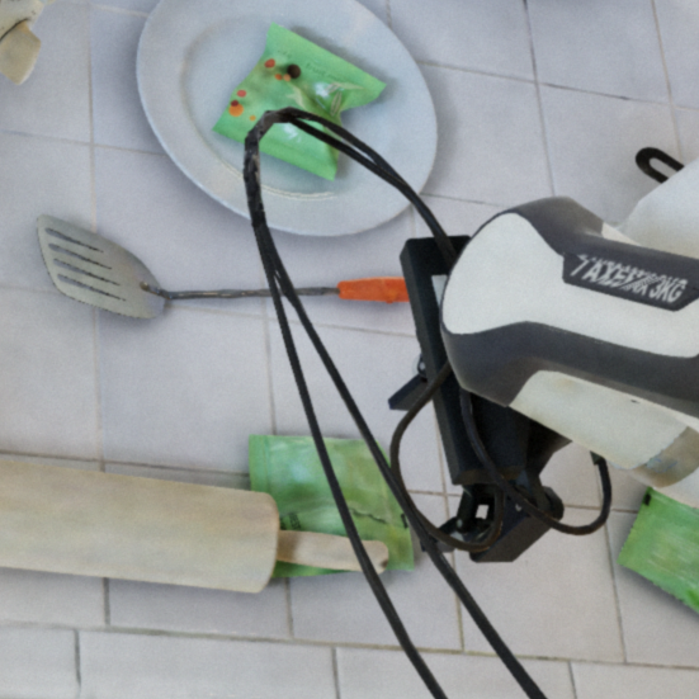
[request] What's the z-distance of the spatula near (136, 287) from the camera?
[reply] 1.28m
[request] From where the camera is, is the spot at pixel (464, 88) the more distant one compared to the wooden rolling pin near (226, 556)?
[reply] yes
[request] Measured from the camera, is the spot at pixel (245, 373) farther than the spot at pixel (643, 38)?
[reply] no
